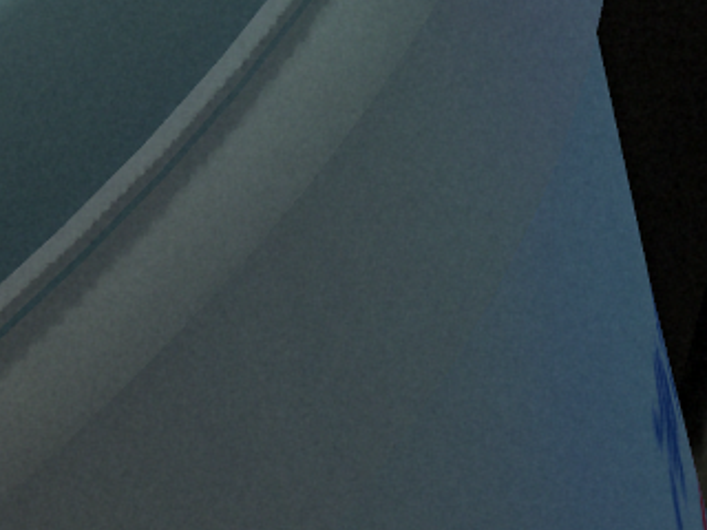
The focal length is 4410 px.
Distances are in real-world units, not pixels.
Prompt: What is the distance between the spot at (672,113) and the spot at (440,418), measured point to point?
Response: approx 413 millimeters

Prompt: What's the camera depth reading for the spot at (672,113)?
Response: The camera is 759 millimeters from the spot at (672,113).

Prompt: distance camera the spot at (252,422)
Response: About 318 millimeters.

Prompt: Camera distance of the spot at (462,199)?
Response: Maybe 340 millimeters.

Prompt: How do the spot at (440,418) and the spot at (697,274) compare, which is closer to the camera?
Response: It's the spot at (440,418).

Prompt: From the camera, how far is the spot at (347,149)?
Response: 325 millimeters, roughly.

